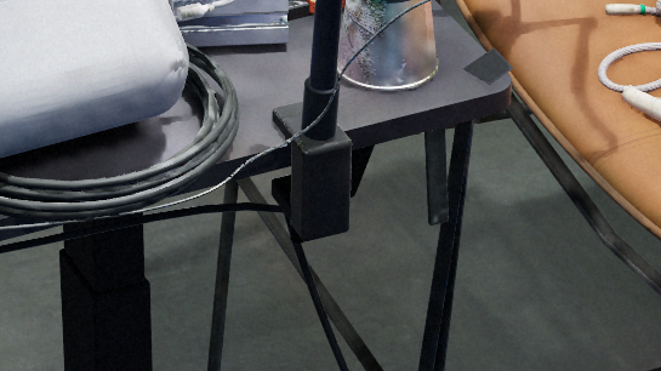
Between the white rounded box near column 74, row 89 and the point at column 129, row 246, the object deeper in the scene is the point at column 129, row 246.
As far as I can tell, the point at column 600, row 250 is 3.58 m from the camera.
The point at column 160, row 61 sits 2.27 m from the camera.
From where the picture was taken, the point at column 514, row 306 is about 3.50 m away.
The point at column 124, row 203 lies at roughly 2.25 m from the camera.
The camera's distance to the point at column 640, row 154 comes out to 2.43 m.
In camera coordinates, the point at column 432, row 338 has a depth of 2.77 m.
